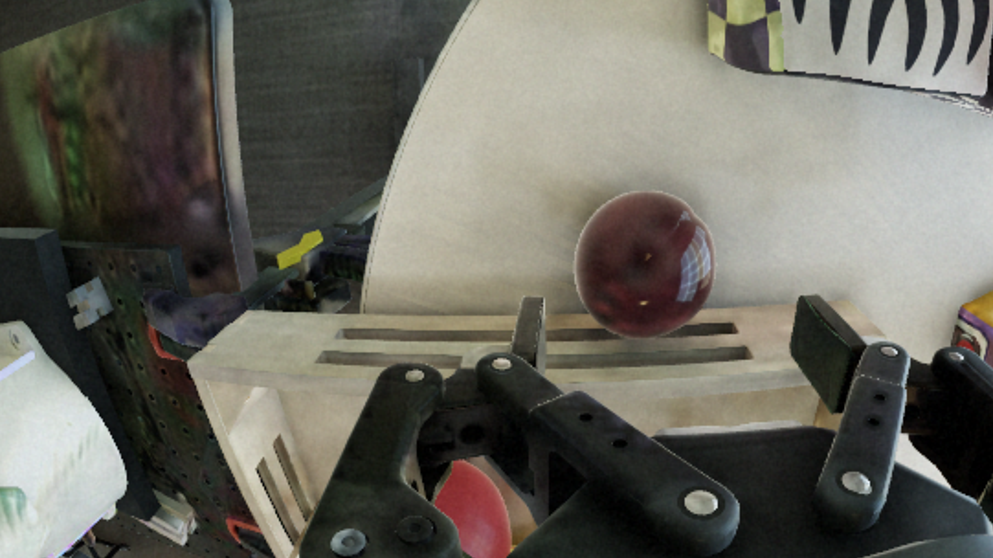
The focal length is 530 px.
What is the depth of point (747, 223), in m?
0.221
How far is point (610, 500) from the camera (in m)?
0.076
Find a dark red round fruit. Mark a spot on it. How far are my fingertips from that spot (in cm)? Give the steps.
Where the fingertips would meet: pixel (670, 311), depth ≈ 16.9 cm
Dark red round fruit: pixel (632, 235), depth ≈ 17.7 cm
Forward = object depth - fingertip depth = 17.7 - 16.9 = 0.8 cm
Right of the fingertips ≈ -1.2 cm
Down from the fingertips ≈ -2.4 cm
Distance = √(forward² + right² + down²) = √(0.8² + (-1.2)² + (-2.4)²) = 2.8 cm
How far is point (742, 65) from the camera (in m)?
0.156
